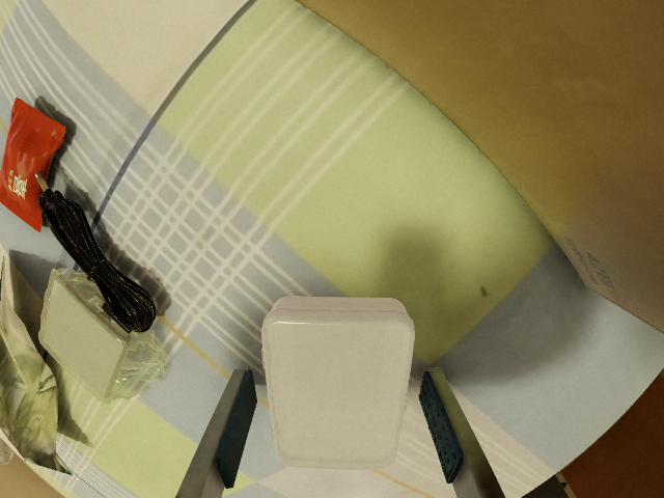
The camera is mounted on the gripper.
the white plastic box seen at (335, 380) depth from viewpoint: 11.7 centimeters
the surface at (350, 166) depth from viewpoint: 12.2 centimeters
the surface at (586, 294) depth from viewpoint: 12.9 centimeters
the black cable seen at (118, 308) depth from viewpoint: 12.8 centimeters
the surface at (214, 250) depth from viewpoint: 13.3 centimeters
